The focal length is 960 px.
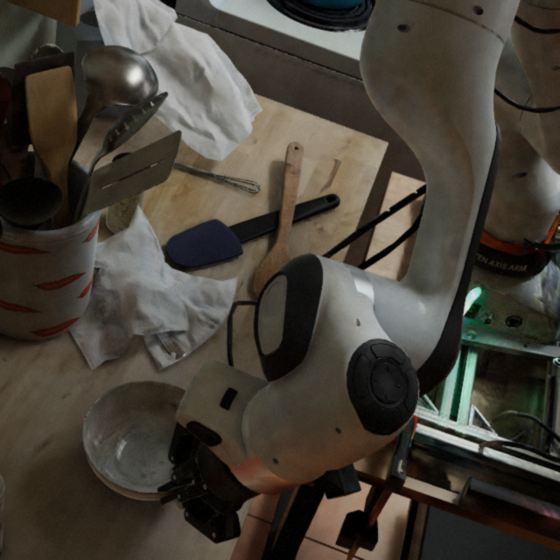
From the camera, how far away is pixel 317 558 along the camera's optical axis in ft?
6.749

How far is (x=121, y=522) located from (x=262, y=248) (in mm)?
471

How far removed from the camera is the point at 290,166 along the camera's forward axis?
56.35 inches

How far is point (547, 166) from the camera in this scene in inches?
47.07

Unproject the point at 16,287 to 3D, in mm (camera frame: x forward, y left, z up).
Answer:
(1074, 294, -8)

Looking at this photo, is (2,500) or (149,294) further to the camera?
(149,294)

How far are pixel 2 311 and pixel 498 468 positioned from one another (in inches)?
24.70

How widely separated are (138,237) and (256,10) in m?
0.730

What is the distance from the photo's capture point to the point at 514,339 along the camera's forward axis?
1.315 m

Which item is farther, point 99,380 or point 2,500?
point 99,380

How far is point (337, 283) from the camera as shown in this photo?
2.549 feet

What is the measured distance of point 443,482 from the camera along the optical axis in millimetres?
1188

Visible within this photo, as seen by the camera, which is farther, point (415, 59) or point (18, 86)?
point (18, 86)

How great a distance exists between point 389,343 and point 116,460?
41.6cm

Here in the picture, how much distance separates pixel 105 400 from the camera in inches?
40.77

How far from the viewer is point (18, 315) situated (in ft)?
3.626

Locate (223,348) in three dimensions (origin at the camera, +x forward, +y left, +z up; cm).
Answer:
(119.7, 7.0, -8.5)
